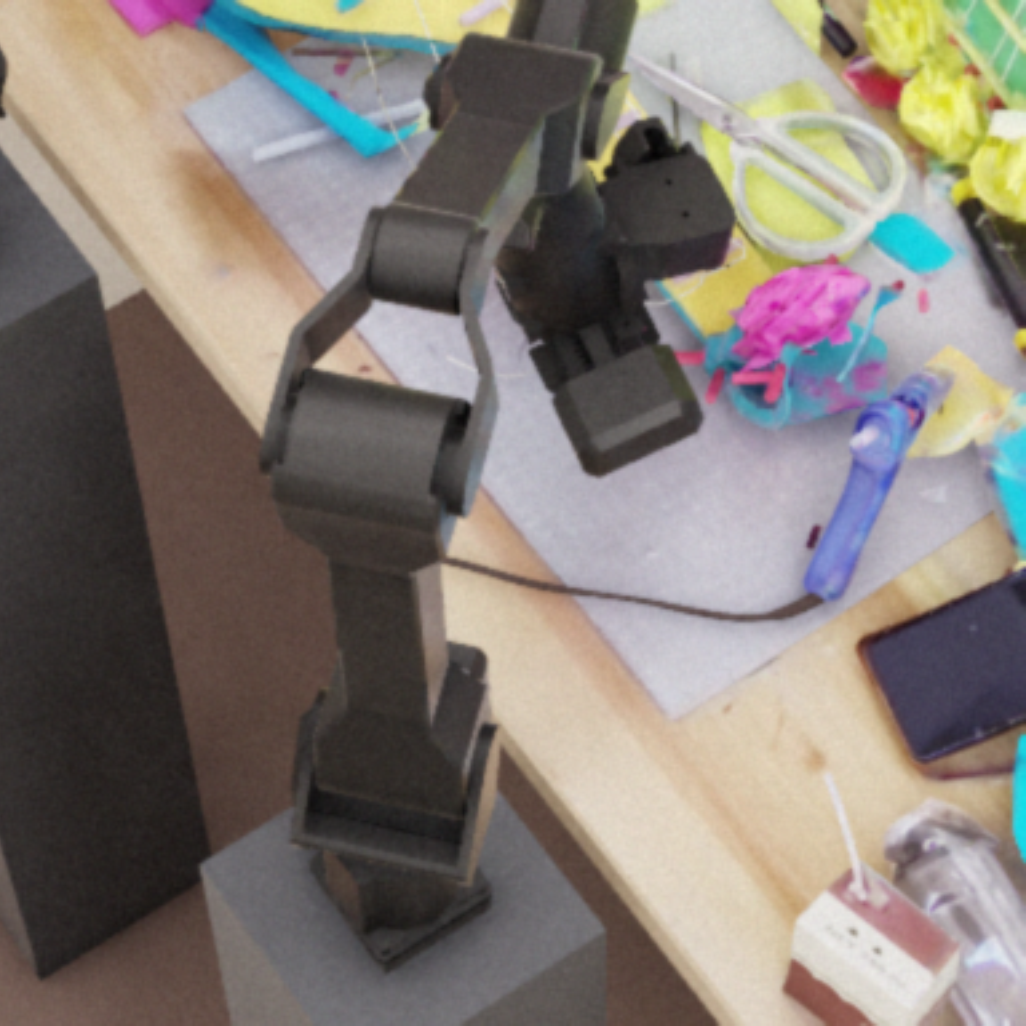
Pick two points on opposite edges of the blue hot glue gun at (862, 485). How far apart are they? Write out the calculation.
True size ≈ 12.6 cm
Endpoints: (807, 591), (926, 366)
Apparent size = √((926 − 807)² + (591 − 366)²) = 255 px
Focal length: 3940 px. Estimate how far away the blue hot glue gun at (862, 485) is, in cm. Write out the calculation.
Distance from the camera = focal length × true size ÷ apparent size = 3940 × 12.6 ÷ 255 = 194.7 cm
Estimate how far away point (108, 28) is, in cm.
215.0
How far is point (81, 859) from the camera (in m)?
2.569
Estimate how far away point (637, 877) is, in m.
1.875
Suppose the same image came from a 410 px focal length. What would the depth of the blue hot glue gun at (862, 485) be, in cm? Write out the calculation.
Distance from the camera = focal length × true size ÷ apparent size = 410 × 12.6 ÷ 255 = 20.3 cm
